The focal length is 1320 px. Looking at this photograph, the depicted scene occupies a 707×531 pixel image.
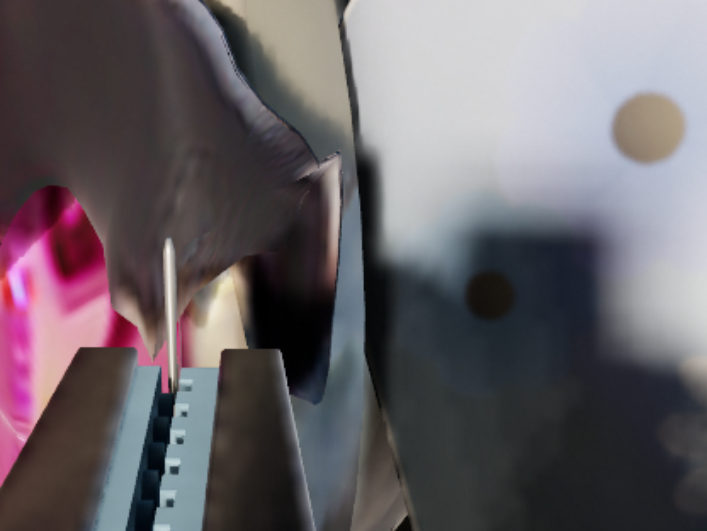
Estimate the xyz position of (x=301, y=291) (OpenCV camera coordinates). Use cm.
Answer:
(-0.6, 0.3, 15.9)

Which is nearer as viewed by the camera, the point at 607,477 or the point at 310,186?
the point at 310,186

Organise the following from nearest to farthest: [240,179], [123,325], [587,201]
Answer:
[240,179]
[587,201]
[123,325]

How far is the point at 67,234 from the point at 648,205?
89 millimetres

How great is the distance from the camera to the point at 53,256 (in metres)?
0.208

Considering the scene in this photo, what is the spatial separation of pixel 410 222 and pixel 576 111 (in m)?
0.030

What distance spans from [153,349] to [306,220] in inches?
1.03

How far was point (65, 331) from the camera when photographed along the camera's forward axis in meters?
0.213

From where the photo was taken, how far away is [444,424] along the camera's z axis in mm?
205

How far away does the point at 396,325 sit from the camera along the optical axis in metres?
0.206

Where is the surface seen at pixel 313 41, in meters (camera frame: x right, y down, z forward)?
(-0.006, -0.031, 0.184)

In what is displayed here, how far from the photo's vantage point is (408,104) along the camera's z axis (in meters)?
0.200

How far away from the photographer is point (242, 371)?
0.329 ft

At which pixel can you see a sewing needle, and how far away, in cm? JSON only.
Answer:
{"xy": [174, 358], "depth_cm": 10.3}

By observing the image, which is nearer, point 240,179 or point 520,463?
point 240,179

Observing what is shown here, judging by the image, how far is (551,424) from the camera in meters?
0.198

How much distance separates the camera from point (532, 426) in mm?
200
